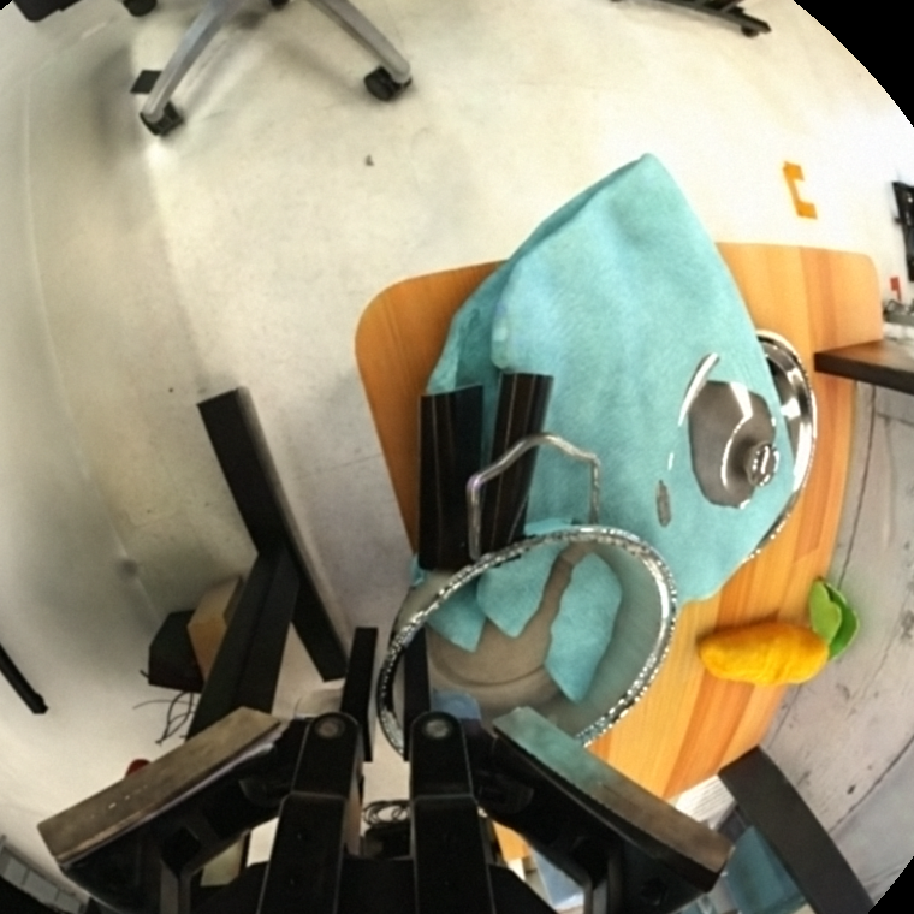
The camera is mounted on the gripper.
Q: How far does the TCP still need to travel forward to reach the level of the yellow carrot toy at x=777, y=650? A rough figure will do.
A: Around 1 cm forward.
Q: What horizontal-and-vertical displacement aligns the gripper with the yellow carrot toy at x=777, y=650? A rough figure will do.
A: You'd go 20 cm right and 4 cm down.
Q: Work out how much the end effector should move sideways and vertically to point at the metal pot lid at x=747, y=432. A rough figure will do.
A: Move 13 cm right and 7 cm up to align with the metal pot lid at x=747, y=432.
